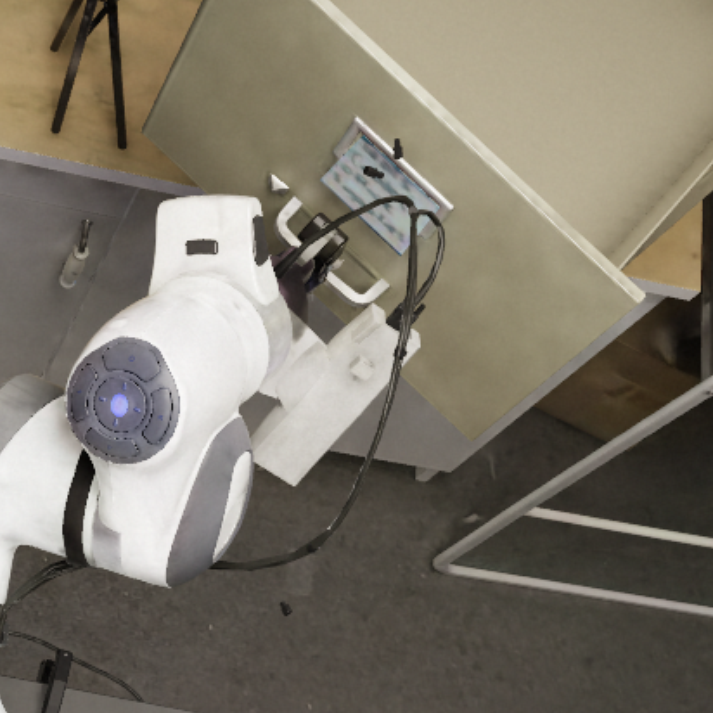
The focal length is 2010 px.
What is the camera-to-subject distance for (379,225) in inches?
55.01

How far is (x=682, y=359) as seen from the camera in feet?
9.423

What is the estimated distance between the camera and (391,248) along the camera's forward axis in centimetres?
140.7

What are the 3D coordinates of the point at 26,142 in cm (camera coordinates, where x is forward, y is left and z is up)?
(200.4, 33.0, 21.4)

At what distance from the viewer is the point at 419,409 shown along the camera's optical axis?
2665 millimetres

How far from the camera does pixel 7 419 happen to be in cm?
120.4

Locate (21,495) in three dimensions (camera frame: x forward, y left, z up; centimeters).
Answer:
(119.7, 20.0, -8.3)

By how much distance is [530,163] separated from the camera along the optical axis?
1.634 metres

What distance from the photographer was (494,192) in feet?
4.241

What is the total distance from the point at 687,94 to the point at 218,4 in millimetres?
515

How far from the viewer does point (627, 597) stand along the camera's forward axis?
302.7 centimetres

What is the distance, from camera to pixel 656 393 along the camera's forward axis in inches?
115.86

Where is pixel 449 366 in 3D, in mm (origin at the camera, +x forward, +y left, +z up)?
(1486, -68, -7)
